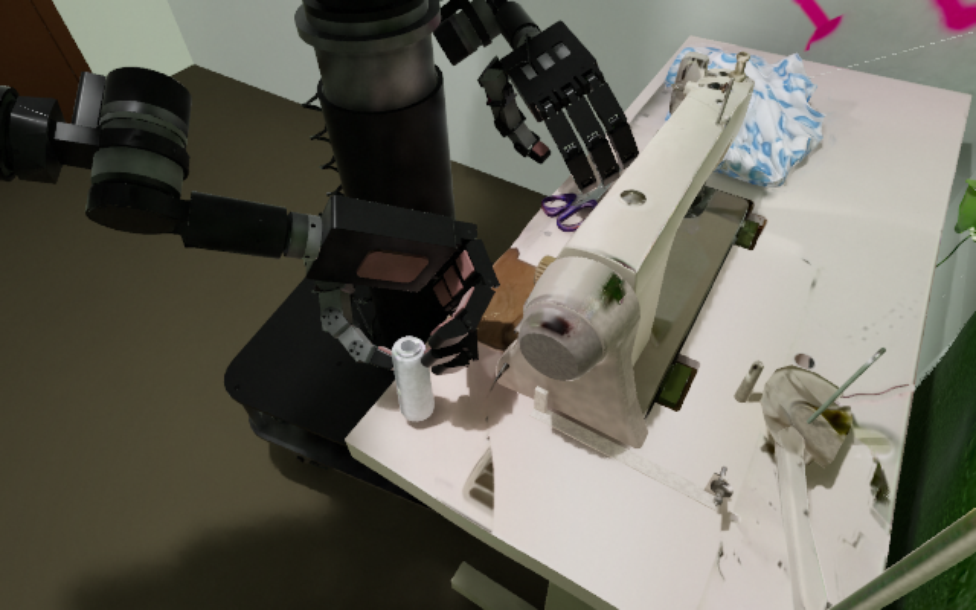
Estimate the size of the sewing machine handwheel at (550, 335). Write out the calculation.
Real span ≈ 8.0 cm
Edge pixels: (526, 311), (587, 371)
Span in pixels = √((587 - 526)² + (371 - 311)²) = 86 px
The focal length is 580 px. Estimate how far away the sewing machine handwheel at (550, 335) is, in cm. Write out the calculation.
Depth = focal length × real span / span in pixels = 580 × 8.0 / 86 = 54.0 cm
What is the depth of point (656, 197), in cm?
60.9
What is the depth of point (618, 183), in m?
0.634
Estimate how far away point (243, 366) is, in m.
1.165
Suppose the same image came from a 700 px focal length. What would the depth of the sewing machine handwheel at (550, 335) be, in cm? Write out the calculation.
Depth = focal length × real span / span in pixels = 700 × 8.0 / 86 = 65.1 cm
